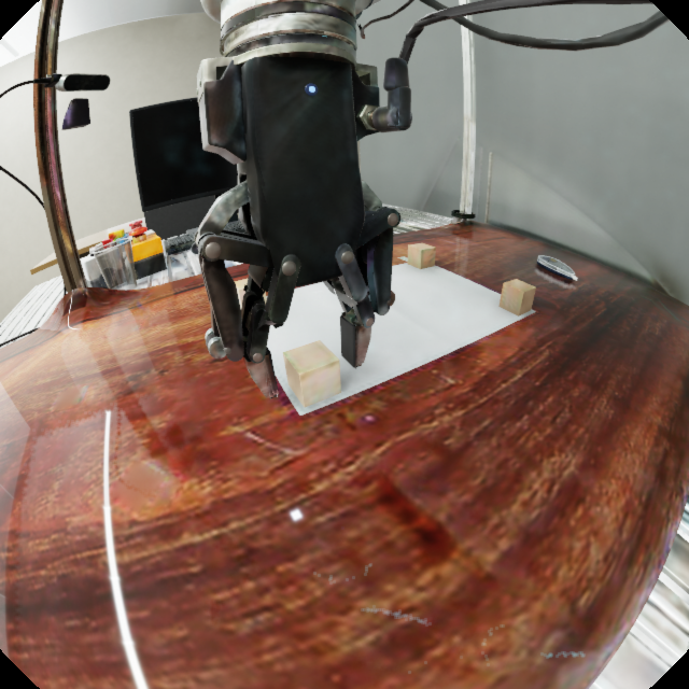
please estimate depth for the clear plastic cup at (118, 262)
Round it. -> The camera is 16 inches from the clear plastic cup at (118, 262).
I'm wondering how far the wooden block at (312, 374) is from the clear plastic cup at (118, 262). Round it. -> 16 inches
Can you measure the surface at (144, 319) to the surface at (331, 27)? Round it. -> Best guess: 15 inches.
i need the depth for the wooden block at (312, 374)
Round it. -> The wooden block at (312, 374) sits about 8 inches away.
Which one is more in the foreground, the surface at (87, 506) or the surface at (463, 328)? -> The surface at (87, 506) sits closer.
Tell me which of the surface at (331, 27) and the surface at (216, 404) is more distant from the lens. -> The surface at (216, 404) is the more distant one.
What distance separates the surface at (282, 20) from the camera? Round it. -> 3 inches.
